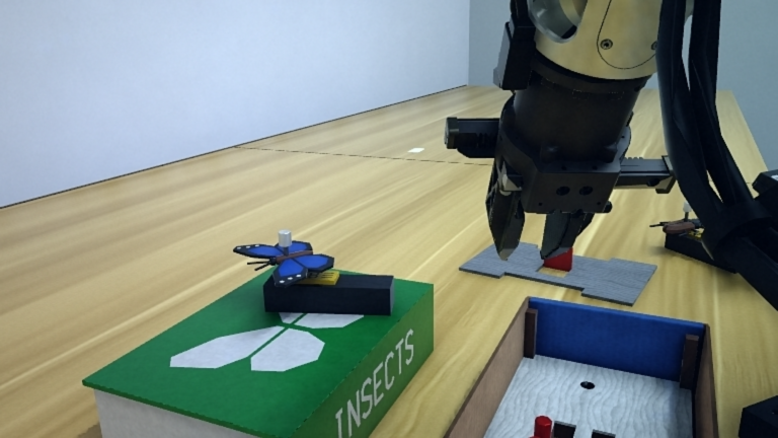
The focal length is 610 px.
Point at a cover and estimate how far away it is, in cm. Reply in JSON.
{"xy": [592, 279], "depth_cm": 65.8}
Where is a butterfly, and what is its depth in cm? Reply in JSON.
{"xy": [304, 259], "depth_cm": 45.8}
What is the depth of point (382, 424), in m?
0.429
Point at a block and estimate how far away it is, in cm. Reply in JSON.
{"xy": [341, 297], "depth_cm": 45.2}
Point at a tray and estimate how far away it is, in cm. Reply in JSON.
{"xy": [559, 327], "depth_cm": 47.4}
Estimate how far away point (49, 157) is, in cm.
108.2
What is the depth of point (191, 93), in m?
1.381
